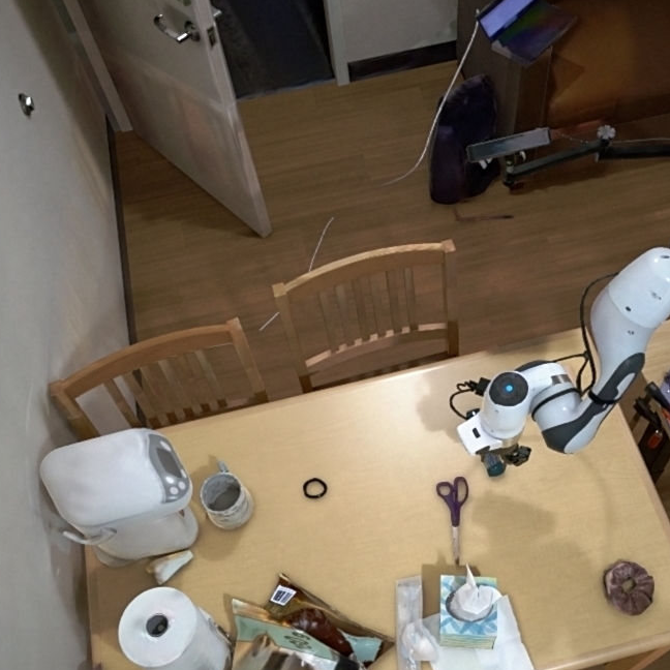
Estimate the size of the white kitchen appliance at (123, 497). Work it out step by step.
Actual span: about 26.2 cm
Endpoints: (61, 515), (190, 479)
Span in pixels = sqrt((190 - 61)^2 + (515 - 479)^2) = 134 px
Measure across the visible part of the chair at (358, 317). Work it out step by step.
Actual span: about 47.0 cm
Endpoints: (285, 335), (457, 293)
Span in pixels = sqrt((457 - 285)^2 + (335 - 293)^2) = 177 px
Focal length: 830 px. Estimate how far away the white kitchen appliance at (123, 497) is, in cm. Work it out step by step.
Depth = focal length * actual span / span in pixels = 830 * 26.2 / 134 = 162.3 cm
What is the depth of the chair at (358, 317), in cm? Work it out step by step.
Depth = focal length * actual span / span in pixels = 830 * 47.0 / 177 = 220.4 cm
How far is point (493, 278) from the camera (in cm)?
307.0
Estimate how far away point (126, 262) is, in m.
3.157
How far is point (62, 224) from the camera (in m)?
2.406
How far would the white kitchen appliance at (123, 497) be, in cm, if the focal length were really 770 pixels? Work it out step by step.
Depth = focal length * actual span / span in pixels = 770 * 26.2 / 134 = 150.6 cm
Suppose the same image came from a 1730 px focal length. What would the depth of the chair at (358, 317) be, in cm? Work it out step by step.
Depth = focal length * actual span / span in pixels = 1730 * 47.0 / 177 = 459.4 cm
